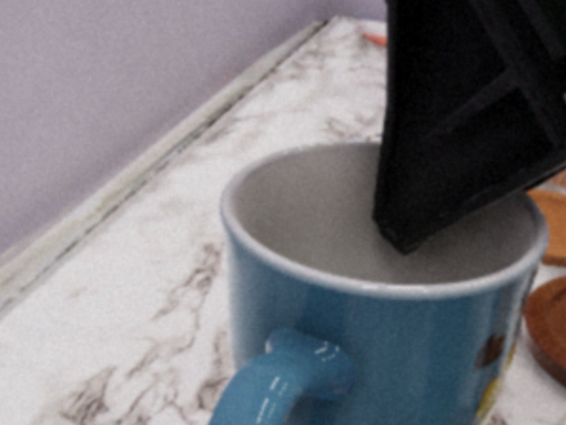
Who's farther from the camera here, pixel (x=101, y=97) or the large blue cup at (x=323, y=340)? Pixel (x=101, y=97).
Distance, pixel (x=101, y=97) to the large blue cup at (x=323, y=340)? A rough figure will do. 0.42m.
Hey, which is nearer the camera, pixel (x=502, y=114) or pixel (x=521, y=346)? Pixel (x=502, y=114).
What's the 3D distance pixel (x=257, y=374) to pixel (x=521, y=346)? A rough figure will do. 0.29m.
